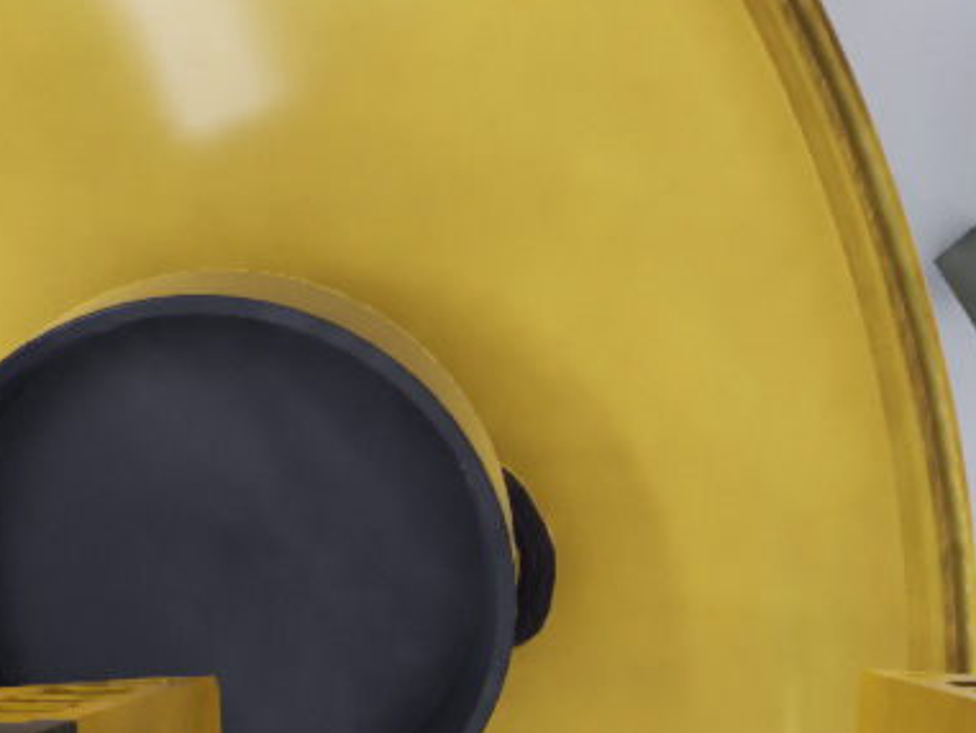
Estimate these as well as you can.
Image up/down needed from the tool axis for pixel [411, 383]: up
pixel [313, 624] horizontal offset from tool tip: left 4 centimetres
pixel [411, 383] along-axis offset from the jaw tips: 3 centimetres
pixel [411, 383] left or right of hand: left
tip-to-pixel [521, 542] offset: left 0 centimetres, up 1 centimetre, forward 5 centimetres
